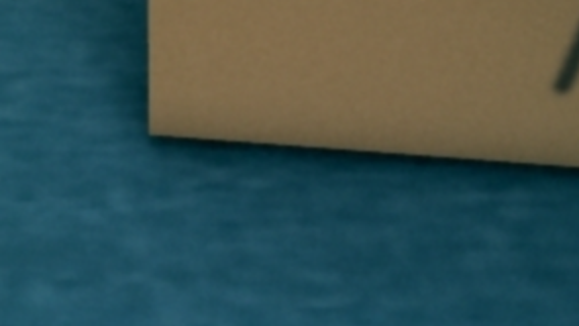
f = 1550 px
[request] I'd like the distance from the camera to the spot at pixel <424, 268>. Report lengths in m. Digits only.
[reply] 0.183
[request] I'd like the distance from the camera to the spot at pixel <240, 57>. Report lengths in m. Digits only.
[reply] 0.196
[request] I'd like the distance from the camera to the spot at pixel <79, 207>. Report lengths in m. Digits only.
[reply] 0.191
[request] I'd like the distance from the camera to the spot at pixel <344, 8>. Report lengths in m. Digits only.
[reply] 0.191
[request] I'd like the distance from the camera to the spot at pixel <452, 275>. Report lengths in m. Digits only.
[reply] 0.182
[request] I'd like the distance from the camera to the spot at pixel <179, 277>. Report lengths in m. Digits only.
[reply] 0.179
